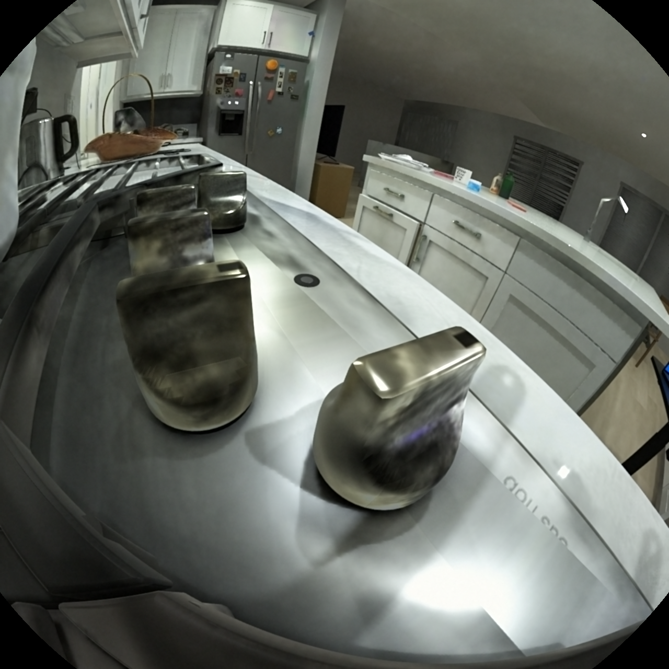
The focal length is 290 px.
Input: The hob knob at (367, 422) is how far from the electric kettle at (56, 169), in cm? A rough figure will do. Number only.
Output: 90
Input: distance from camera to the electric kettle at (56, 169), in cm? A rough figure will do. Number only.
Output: 40
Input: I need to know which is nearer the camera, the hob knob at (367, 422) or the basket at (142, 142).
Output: hob knob
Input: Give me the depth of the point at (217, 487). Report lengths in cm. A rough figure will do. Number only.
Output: 7
